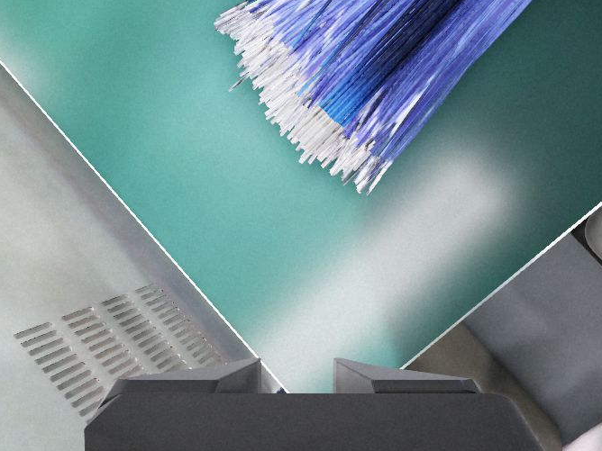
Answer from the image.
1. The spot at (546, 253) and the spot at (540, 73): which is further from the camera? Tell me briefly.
The spot at (546, 253) is further.
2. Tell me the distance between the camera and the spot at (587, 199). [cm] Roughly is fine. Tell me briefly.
29 cm.
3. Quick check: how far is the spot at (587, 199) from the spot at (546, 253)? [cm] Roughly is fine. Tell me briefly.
approx 84 cm
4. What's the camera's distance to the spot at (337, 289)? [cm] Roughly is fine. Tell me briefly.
Roughly 33 cm.
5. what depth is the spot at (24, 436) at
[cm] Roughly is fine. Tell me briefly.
About 31 cm from the camera.
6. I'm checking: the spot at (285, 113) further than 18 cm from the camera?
Yes.
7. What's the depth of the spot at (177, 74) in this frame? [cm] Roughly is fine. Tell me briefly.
It's roughly 34 cm from the lens.
